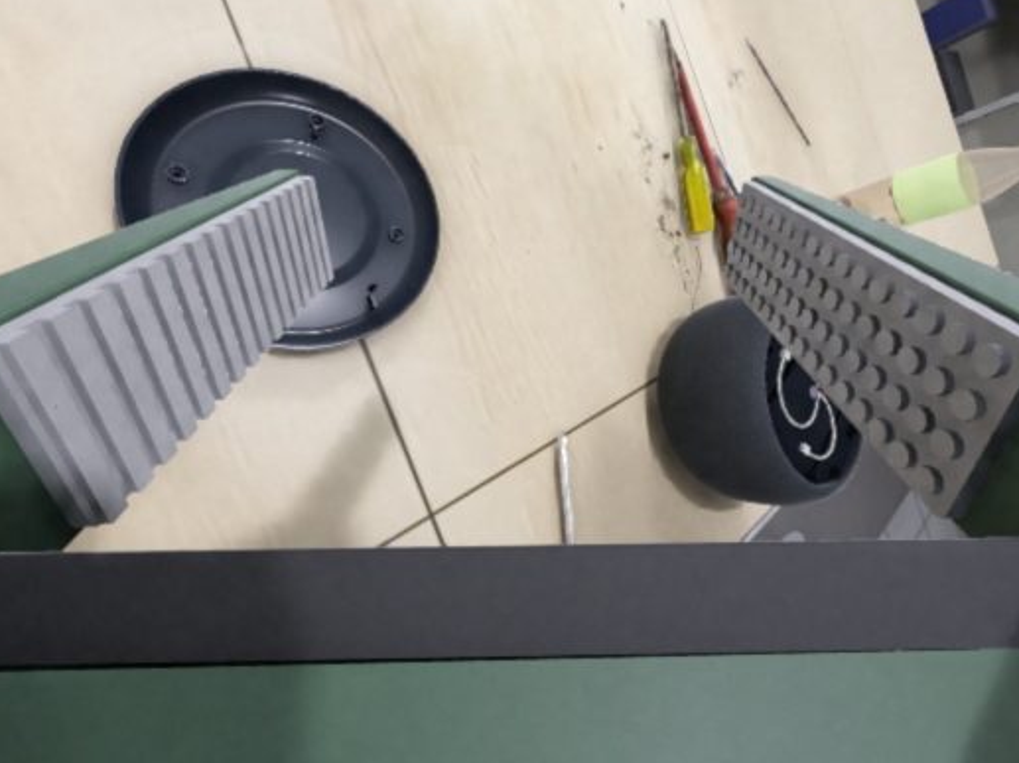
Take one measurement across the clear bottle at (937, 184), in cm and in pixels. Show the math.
True size ≈ 6.1 cm
Edges: (930, 162), (947, 214)
Size in the image = √((947 − 930)² + (214 − 162)²) = 55 px
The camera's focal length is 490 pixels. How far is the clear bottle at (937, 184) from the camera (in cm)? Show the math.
Distance from the camera = focal length × true size ÷ size in the image = 490 × 6.1 ÷ 55 = 54.3 cm
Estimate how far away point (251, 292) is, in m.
0.076
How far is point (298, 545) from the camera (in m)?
0.246
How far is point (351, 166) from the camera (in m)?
0.289
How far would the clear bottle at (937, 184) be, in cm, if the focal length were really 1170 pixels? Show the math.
Distance from the camera = focal length × true size ÷ size in the image = 1170 × 6.1 ÷ 55 = 129.8 cm
